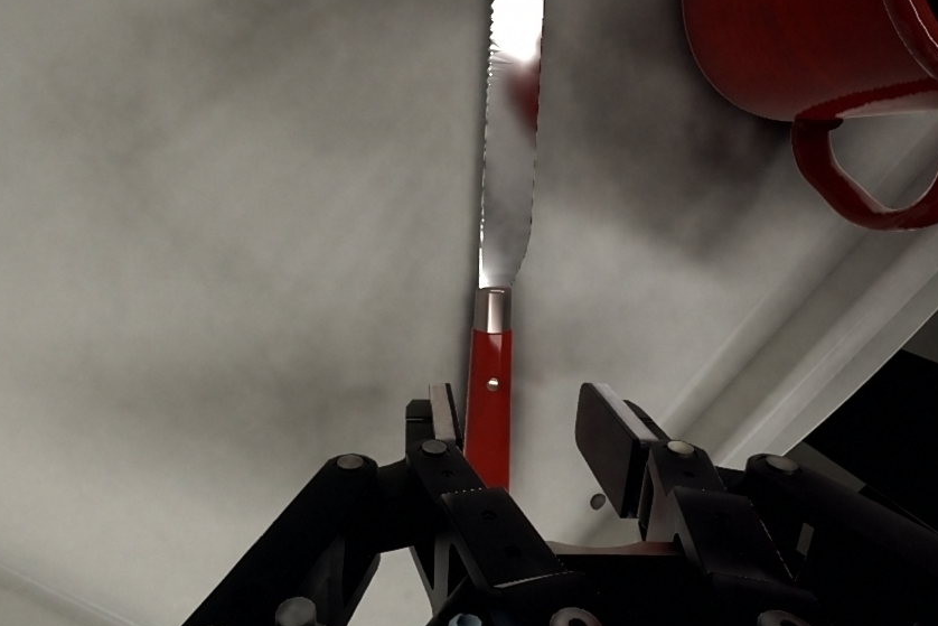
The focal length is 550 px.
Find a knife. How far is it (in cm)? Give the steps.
Position in the image: (482, 454)
Edge pixels: (481, 197), (532, 200)
Size in the image = sqrt((532 - 481)**2 + (200 - 197)**2) = 51 px
Real size ~ 1.7 cm
Distance = focal length * real size / size in the image = 550 * 1.7 / 51 = 18.3 cm
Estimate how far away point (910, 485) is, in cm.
25.9
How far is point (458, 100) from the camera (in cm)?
17.3
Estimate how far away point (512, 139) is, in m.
0.172
